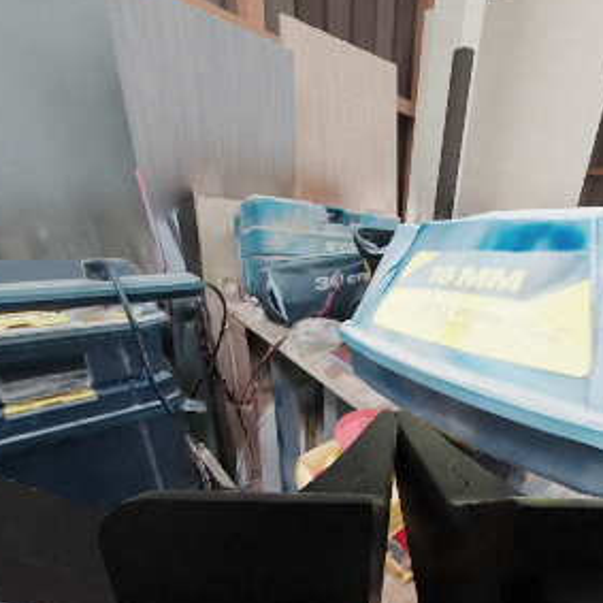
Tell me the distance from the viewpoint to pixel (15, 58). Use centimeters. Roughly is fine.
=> Estimated at 93 cm.
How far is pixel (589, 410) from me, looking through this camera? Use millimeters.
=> I'd say 81 mm.
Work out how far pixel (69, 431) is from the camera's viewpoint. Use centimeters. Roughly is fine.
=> Roughly 55 cm from the viewpoint.
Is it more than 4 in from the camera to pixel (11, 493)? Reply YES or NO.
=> YES
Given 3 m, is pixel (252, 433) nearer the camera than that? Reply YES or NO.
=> YES
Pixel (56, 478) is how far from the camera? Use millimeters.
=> About 567 mm from the camera.
